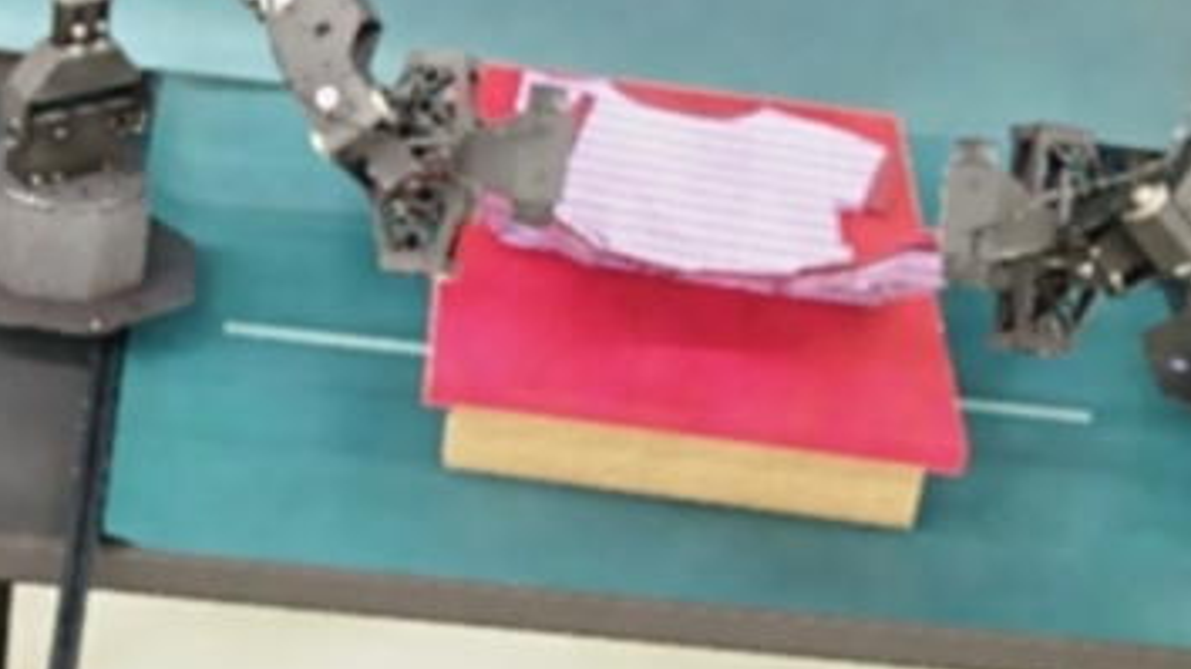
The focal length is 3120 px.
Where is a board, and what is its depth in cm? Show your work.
Pixel: (573, 364)
Opposite edges: (430, 333), (955, 403)
Span in the image = √((955 - 430)² + (403 - 333)²) = 530 px
Actual span ≈ 37.0 cm
Depth = focal length · actual span / span in the image = 3120 · 37.0 / 530 = 217.8 cm
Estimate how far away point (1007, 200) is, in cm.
196.9
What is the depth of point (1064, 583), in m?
2.144
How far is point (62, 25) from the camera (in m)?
2.224
